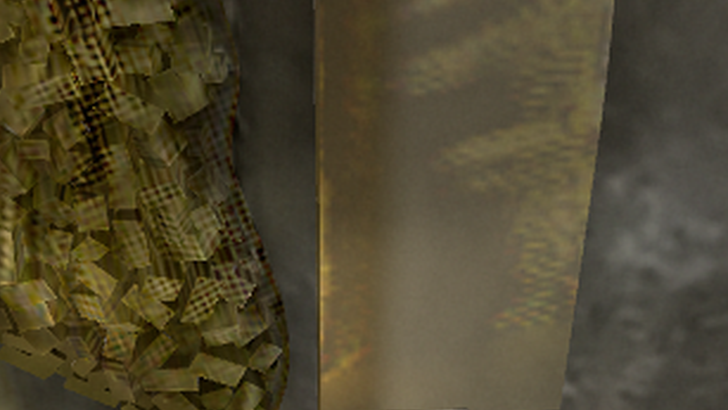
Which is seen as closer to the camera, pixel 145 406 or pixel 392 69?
pixel 392 69

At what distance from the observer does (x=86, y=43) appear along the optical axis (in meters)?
0.069

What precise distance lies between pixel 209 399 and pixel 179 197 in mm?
21

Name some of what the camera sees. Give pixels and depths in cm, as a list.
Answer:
- kitchen knife (513, 67): 7.1 cm

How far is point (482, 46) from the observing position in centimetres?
7.0

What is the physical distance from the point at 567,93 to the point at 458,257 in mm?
16

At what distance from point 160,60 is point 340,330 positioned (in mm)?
26

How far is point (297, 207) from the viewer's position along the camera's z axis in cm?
8.2

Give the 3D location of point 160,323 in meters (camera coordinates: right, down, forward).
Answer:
(-0.017, 0.010, 0.081)

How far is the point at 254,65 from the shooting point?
0.248ft

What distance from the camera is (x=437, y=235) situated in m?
0.077

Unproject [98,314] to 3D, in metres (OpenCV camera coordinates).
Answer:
(-0.021, 0.009, 0.080)

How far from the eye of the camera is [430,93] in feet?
0.233

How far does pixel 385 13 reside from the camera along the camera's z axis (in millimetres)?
68

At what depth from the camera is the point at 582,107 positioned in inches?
2.87

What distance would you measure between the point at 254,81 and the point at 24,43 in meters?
0.017
